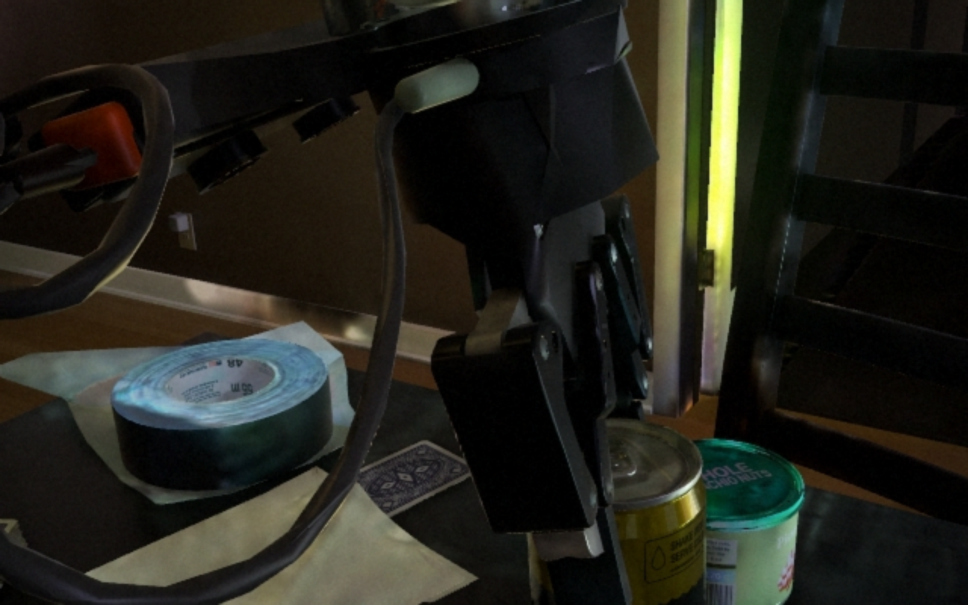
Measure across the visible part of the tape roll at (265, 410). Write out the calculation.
Physical size ≈ 14.8 cm
Edge pixels: (116, 432), (330, 396)
Size in pixels = √((330 − 116)² + (432 − 396)²) = 217 px
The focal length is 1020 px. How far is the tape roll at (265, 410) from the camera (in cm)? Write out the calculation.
Depth = focal length × physical size ÷ size in pixels = 1020 × 14.8 ÷ 217 = 69.6 cm
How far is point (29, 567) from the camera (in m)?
0.113
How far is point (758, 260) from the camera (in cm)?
108.0
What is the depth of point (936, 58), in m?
0.947
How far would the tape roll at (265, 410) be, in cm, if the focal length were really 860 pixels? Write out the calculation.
Depth = focal length × physical size ÷ size in pixels = 860 × 14.8 ÷ 217 = 58.7 cm
